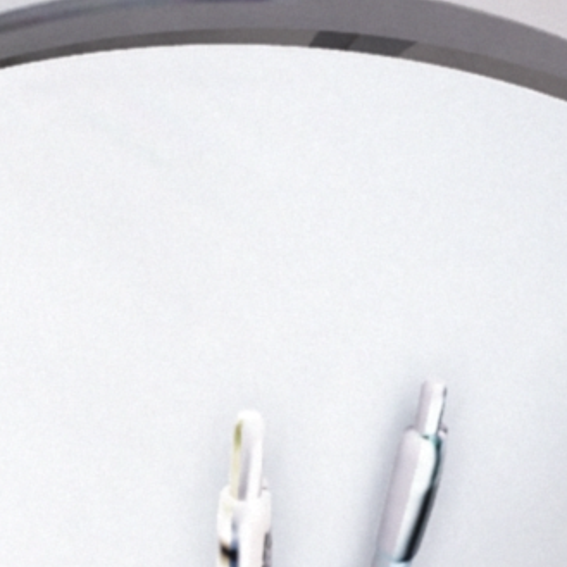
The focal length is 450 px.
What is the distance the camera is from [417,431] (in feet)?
0.264

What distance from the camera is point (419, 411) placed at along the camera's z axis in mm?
80

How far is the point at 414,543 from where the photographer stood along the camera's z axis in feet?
0.266

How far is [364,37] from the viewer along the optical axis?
0.217 m

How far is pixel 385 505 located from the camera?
8.4 centimetres

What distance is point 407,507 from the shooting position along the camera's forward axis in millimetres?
79

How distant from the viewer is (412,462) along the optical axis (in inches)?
3.09

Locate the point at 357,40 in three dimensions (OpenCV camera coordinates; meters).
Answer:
(0.045, -0.134, 0.223)

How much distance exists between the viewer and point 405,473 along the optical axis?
0.079m

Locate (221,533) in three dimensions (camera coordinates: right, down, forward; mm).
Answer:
(-10, 43, 69)

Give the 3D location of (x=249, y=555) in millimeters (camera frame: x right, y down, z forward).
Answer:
(-5, 47, 68)

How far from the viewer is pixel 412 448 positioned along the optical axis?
0.079m
